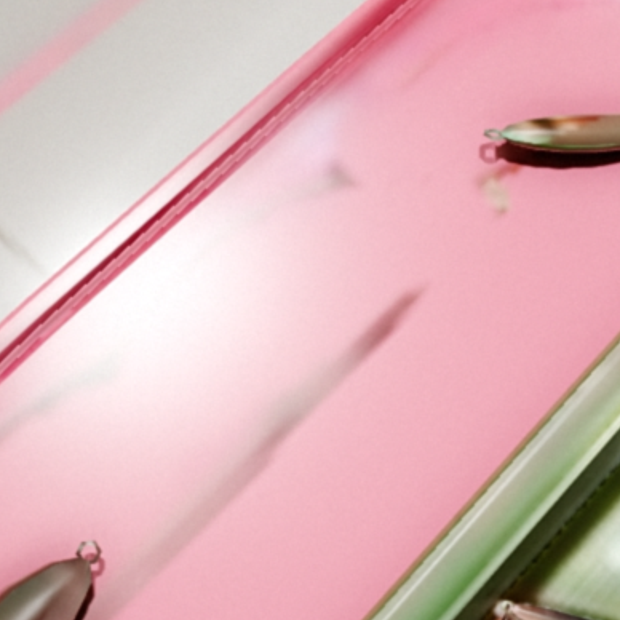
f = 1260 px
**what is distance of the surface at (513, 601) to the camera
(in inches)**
8.0 inches.

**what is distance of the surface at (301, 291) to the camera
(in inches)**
8.5 inches.

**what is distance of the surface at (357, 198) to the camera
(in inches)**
8.7 inches.

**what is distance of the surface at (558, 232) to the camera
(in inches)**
8.8 inches.

